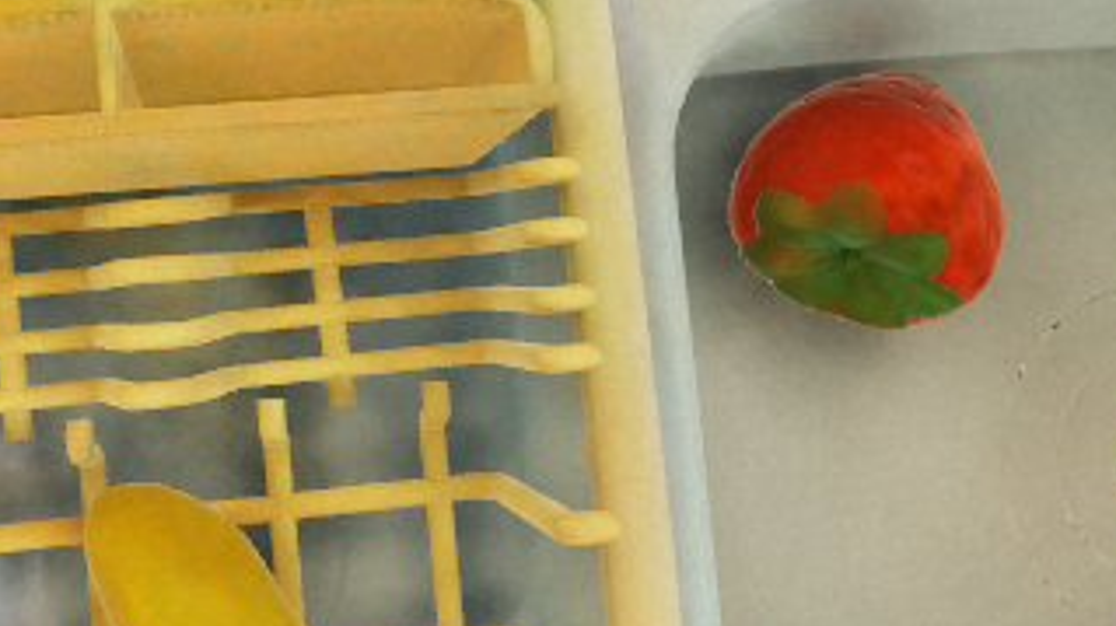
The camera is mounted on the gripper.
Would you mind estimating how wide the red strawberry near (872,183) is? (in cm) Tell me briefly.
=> Maybe 4.0 centimetres.
